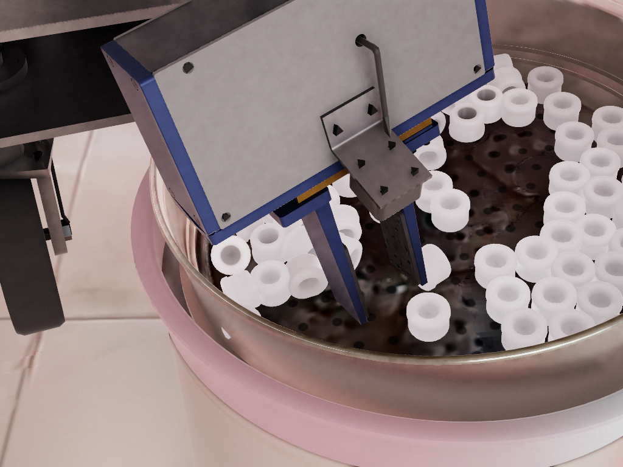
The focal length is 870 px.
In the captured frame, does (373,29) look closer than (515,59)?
Yes

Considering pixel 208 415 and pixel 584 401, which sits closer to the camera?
pixel 584 401

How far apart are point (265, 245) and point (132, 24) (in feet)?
1.15

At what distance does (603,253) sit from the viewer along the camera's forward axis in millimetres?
489

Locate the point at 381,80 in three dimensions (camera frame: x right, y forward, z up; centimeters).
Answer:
(2.8, 35.7, 6.2)

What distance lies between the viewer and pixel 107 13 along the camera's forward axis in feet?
2.02

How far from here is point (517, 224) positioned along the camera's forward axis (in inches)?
20.99

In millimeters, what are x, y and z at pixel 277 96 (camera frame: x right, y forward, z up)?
(-14, 347, 54)

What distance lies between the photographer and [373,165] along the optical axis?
1.205ft

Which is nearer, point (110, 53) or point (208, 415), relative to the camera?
point (110, 53)

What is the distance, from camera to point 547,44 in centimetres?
60.7

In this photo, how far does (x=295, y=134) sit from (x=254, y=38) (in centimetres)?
4.7

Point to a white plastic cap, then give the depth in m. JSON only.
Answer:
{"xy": [306, 281], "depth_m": 0.509}

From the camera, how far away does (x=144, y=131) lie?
0.36m

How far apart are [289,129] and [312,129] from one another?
0.036 feet

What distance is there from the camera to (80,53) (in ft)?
2.43

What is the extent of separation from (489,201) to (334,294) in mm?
141

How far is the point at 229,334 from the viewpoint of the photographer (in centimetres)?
47.7
